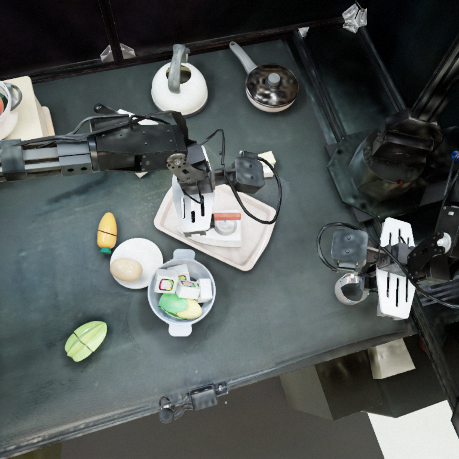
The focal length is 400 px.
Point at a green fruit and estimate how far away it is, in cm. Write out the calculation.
Location: (94, 334)
Edges: (75, 329), (96, 348)
Size in the image = √((96 - 75)² + (348 - 329)²) = 28 px
True size ≈ 5.0 cm
Depth = focal length · true size / size in the image = 400 · 5.0 / 28 = 71.4 cm
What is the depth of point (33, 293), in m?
0.745
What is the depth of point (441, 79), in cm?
62.5
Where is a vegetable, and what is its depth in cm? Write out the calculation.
Location: (173, 304)
Edges: (160, 299), (200, 314)
Size in the image = √((200 - 160)² + (314 - 299)²) = 43 px
True size ≈ 7.7 cm
Depth = focal length · true size / size in the image = 400 · 7.7 / 43 = 71.6 cm
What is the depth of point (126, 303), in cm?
75.1
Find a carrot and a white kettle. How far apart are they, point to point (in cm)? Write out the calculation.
Carrot: at (106, 229), depth ≈ 76.2 cm
White kettle: at (178, 78), depth ≈ 81.1 cm
Gap in the image plane ≈ 32.9 cm
Depth gap = 81.1 - 76.2 = 4.9 cm
Straight-line distance = √(gap in the image plane² + depth gap²) = √(32.9² + 4.9²) = 33.3 cm
